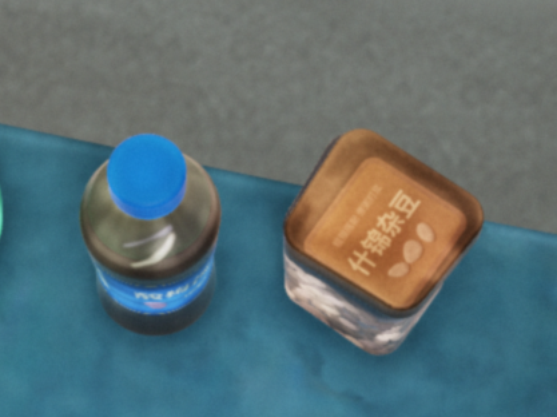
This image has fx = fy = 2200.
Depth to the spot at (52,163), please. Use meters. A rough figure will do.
1.03 metres
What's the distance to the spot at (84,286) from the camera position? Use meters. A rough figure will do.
1.00 metres
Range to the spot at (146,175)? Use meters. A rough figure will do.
0.87 metres
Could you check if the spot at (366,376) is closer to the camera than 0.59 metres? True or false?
false
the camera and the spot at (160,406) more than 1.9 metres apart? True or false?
false
